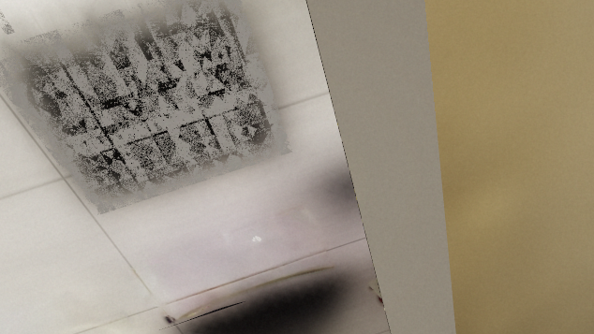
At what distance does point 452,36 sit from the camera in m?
0.43

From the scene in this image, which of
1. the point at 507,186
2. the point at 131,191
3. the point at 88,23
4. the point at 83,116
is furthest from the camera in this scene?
the point at 507,186

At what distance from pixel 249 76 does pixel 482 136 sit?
1.389 feet

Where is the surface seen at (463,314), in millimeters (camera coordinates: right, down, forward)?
(426, 378, 676)

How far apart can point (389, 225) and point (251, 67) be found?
0.39 m

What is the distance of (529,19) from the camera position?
43.4 cm

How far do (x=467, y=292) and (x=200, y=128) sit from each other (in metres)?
0.70

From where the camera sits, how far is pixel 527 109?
1.604 ft

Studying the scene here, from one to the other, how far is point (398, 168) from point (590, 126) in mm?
387

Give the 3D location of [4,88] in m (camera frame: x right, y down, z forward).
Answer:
(-0.392, -0.104, 0.412)

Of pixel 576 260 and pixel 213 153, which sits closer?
pixel 213 153

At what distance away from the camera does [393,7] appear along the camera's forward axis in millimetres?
413

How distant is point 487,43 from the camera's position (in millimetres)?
442

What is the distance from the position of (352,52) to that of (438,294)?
578 millimetres

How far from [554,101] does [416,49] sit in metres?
0.29

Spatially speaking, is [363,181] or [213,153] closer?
[213,153]

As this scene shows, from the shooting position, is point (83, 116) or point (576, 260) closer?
point (83, 116)

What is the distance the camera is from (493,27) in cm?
43.4

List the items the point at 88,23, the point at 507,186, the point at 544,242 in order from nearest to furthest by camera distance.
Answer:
1. the point at 88,23
2. the point at 507,186
3. the point at 544,242

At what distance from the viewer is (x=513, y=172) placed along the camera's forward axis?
1.754 ft

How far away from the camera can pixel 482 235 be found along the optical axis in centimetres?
58.6

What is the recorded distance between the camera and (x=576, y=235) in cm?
61.3

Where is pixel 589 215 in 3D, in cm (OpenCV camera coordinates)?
(66.6, 11.1, 59.5)
